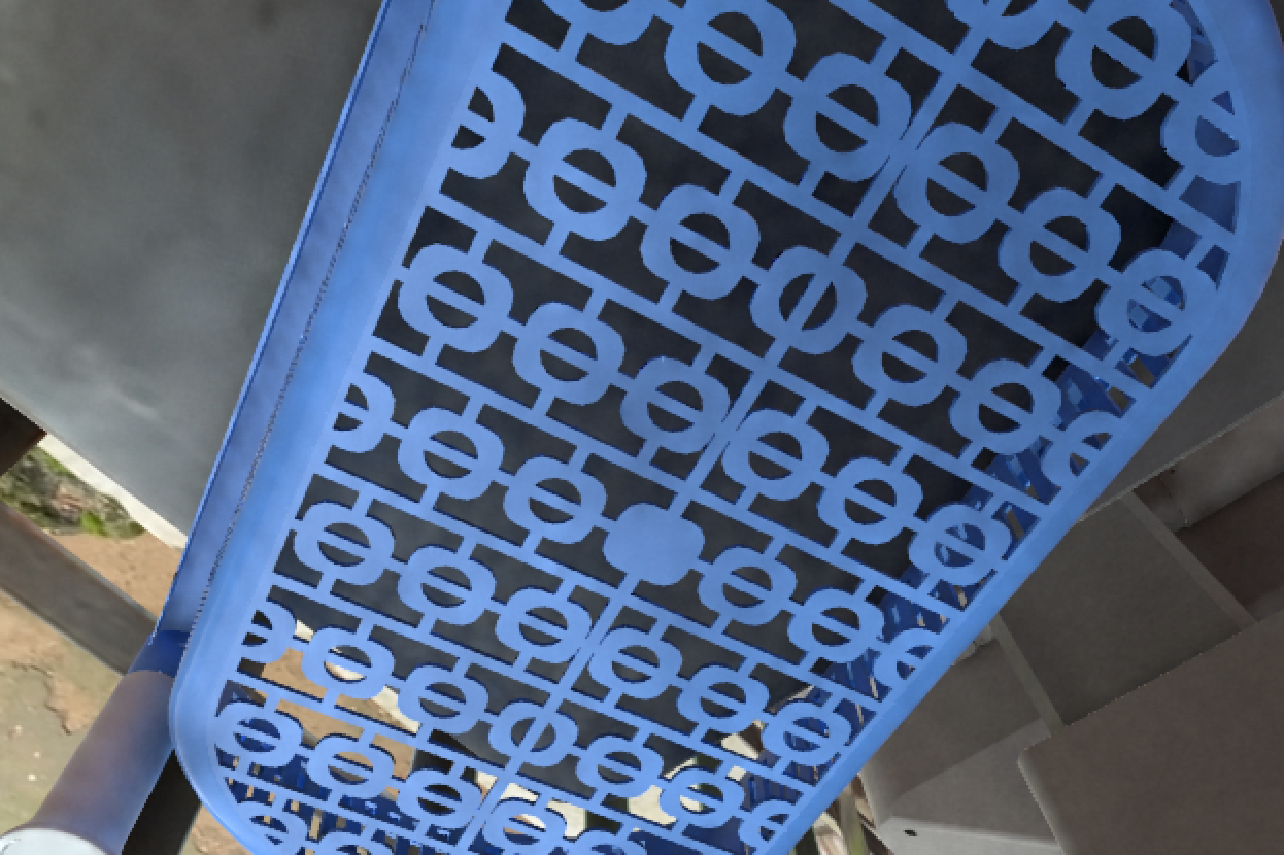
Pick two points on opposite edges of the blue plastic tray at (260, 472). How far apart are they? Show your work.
Real size ≈ 19.7 cm
Opposite edges: (363, 53), (1001, 607)
Apparent size = √((1001 − 363)² + (607 − 53)²) = 845 px
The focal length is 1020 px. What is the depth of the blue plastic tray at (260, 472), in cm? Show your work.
Depth = focal length × real size ÷ apparent size = 1020 × 19.7 ÷ 845 = 23.8 cm
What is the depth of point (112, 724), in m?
0.28
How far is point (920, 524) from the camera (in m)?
0.23
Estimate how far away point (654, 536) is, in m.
0.23
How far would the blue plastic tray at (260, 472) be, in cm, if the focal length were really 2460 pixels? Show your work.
Depth = focal length × real size ÷ apparent size = 2460 × 19.7 ÷ 845 = 57.4 cm
